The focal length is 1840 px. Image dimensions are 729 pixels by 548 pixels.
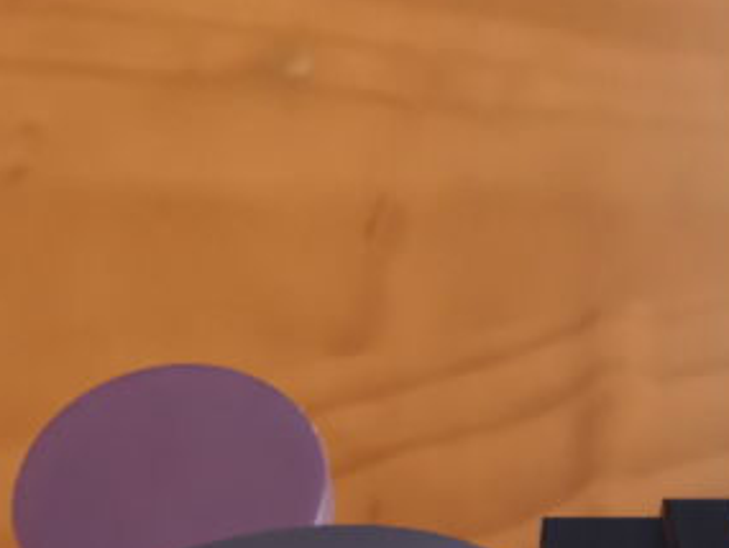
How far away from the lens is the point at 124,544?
0.173m

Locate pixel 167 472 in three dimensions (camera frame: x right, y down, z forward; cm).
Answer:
(-1.9, 1.9, 17.9)

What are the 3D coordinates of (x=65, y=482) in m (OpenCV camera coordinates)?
(-0.029, 0.020, 0.178)

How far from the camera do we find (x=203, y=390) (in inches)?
7.29

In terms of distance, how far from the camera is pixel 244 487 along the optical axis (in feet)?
0.579

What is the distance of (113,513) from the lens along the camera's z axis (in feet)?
0.576

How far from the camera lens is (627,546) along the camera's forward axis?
11.3 cm

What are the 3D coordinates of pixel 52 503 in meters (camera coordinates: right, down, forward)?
(-0.030, 0.022, 0.177)

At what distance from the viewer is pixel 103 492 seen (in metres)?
0.177

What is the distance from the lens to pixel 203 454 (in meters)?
0.180

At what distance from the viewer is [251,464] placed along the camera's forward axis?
0.178m

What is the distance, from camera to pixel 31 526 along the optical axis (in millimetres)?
175
